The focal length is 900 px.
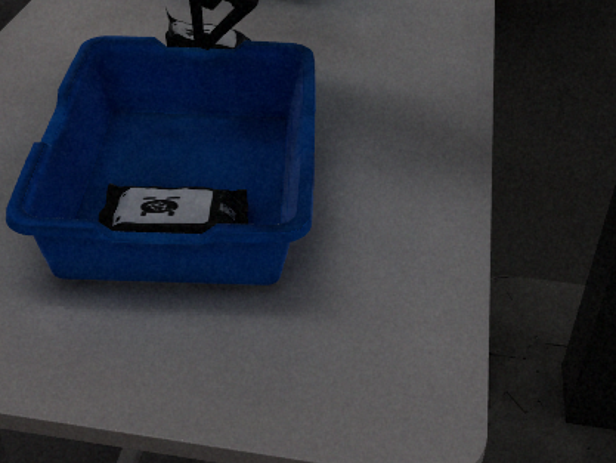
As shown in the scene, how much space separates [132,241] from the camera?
0.69 m

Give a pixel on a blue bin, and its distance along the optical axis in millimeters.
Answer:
(138,93), 954 millimeters

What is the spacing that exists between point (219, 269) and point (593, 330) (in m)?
0.65

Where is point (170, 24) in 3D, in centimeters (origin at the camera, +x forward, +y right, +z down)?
(104.2, -15.8, -23.8)

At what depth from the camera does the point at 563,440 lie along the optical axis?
126.8cm

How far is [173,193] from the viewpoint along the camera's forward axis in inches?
31.76

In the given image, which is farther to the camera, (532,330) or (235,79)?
(532,330)

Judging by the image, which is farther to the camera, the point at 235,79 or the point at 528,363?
the point at 528,363

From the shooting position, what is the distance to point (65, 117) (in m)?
0.83

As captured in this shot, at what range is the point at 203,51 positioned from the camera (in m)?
0.94

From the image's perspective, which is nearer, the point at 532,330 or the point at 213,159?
the point at 213,159

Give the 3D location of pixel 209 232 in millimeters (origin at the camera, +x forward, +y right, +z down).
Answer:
(693, -76, 1)

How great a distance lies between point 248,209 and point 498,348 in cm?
69.8

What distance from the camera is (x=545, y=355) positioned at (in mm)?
1399

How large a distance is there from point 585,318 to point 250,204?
2.020 ft

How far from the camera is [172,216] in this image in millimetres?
776

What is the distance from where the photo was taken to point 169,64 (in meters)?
0.94

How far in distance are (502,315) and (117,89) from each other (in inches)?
30.78
